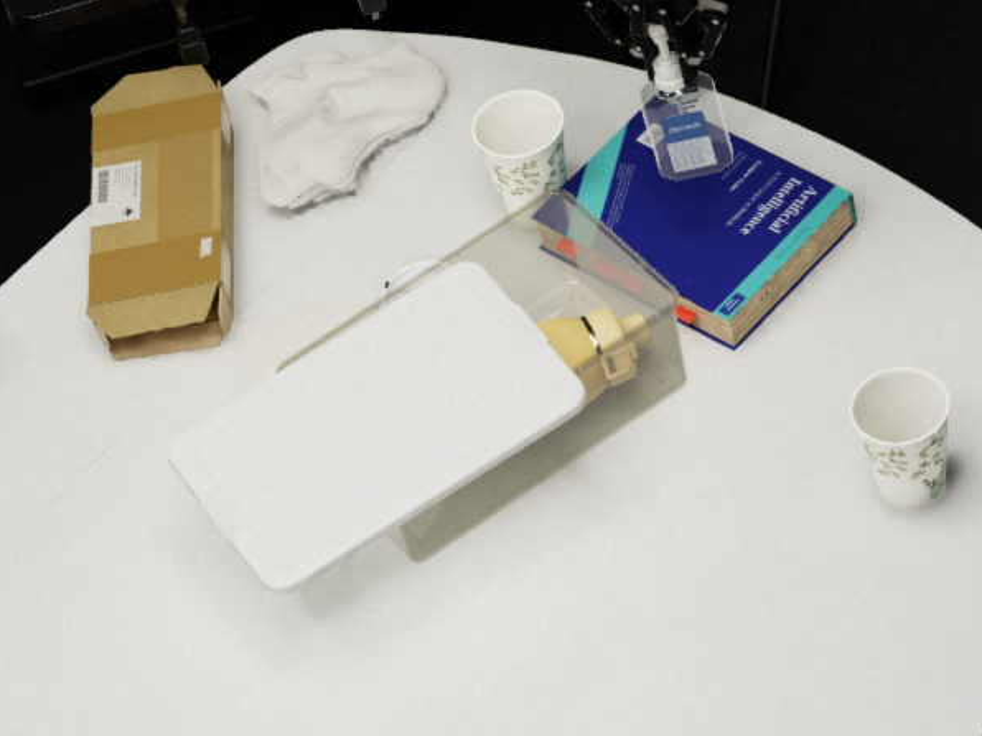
[request] what is distance of the paper cup at pixel 516,114 to the camera
(in m)
[reply] 4.35 meters
[request] what length is the white container lid at pixel 366,425
(in m)
[reply] 0.33 meters
[request] How wide is the brown cardboard box in m?
[reply] 0.13 meters
